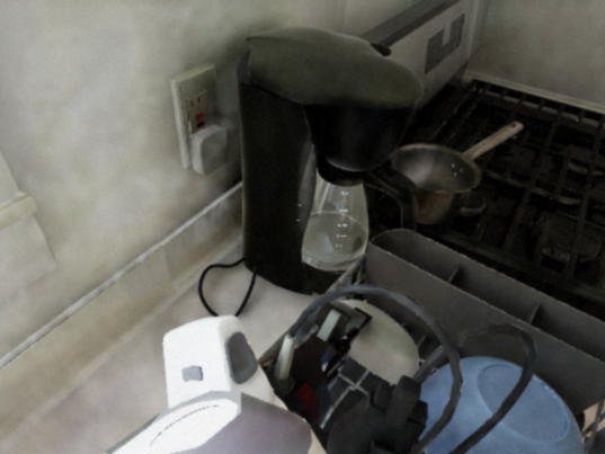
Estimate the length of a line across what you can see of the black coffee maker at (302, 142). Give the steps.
Real span ≈ 35.4 cm
Edge pixels: (248, 269), (348, 35)
Span in the image = √((348 - 248)² + (269 - 35)²) = 254 px
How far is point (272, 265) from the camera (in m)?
0.65
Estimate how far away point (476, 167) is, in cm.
73.8
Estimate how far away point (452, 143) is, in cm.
108.5
